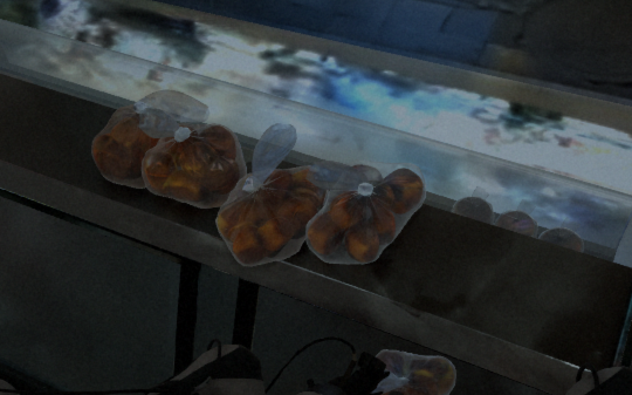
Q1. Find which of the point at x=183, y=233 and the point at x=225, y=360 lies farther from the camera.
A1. The point at x=183, y=233, it's more distant.

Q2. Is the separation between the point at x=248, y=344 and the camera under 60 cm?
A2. no

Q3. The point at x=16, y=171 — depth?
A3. Roughly 128.4 cm.

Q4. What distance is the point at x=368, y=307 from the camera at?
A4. 108.6 cm from the camera.

